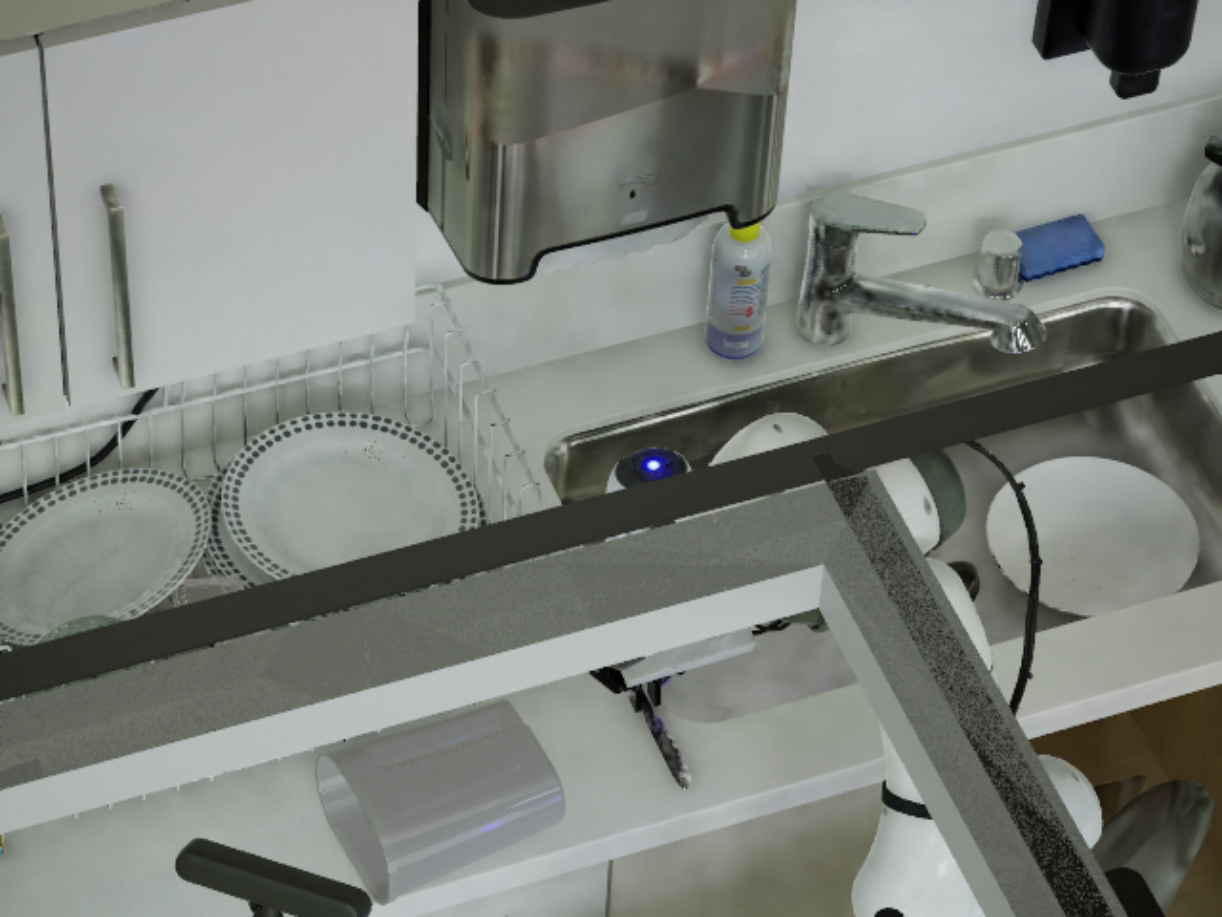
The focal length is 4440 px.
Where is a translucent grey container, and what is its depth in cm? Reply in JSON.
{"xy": [430, 791], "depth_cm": 430.9}
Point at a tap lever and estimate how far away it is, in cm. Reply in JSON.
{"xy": [829, 216], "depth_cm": 473.2}
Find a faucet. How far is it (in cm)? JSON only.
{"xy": [837, 289], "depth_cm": 479.3}
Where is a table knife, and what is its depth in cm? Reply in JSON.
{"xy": [652, 721], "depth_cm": 447.2}
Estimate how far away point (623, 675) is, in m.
4.304
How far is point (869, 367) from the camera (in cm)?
487.8
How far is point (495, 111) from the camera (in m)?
4.234
